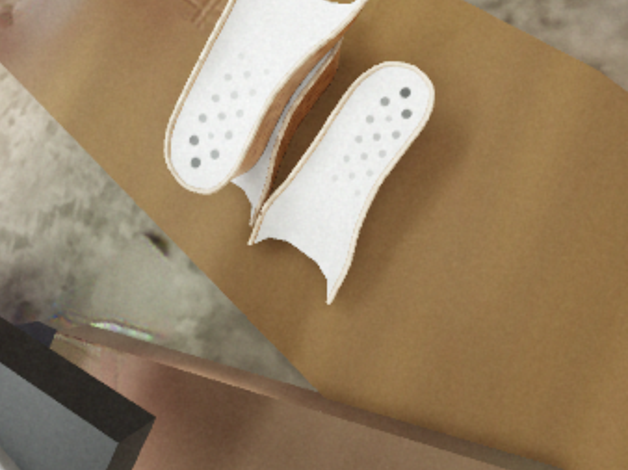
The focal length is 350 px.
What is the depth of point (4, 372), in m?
0.08
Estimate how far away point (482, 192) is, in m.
0.27
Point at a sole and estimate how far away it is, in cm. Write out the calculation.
Position in the image: (366, 112)
Opposite edges: (300, 248), (399, 61)
Size in pixels = √((399 - 300)² + (248 - 61)²) = 212 px
Physical size ≈ 15.4 cm
Depth = focal length · physical size / size in pixels = 350 · 15.4 / 212 = 25.4 cm
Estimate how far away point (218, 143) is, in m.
0.23
